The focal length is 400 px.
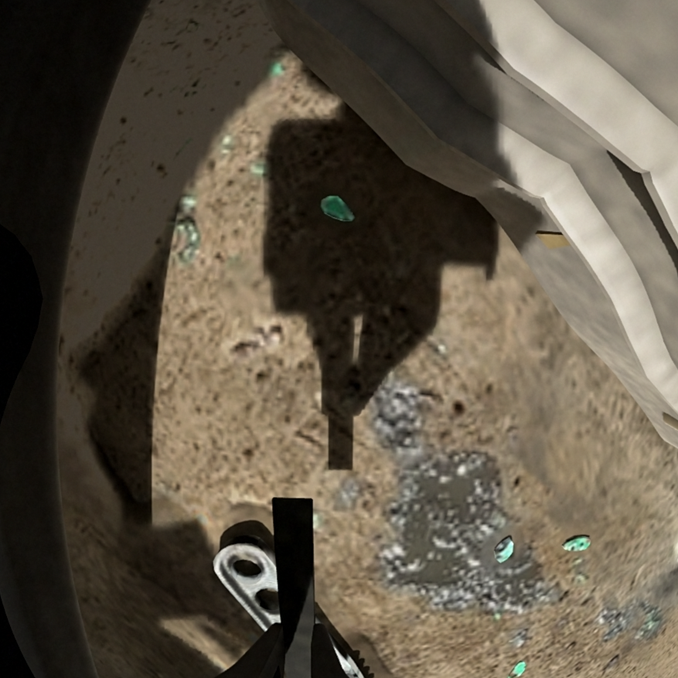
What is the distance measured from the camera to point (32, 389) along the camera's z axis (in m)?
0.09

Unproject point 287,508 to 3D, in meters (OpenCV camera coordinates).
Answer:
(-0.013, 0.044, 0.096)

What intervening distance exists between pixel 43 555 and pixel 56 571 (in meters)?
0.01

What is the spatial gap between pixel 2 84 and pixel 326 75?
0.10m

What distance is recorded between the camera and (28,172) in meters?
0.07

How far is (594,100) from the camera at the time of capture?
41mm

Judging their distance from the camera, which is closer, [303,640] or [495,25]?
[495,25]

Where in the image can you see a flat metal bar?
[235, 580]

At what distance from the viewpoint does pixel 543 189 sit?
77 mm

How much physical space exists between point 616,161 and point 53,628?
206 mm

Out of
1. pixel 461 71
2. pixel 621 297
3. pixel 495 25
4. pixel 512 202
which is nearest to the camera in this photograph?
pixel 495 25

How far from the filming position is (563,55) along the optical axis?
1.52 inches

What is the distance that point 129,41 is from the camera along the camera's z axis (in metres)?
0.10

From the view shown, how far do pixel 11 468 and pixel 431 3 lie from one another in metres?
0.14

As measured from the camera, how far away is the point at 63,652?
0.09 m

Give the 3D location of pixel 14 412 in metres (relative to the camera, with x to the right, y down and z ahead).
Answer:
(-0.088, 0.019, 0.080)

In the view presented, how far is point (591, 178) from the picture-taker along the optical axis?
0.07 metres
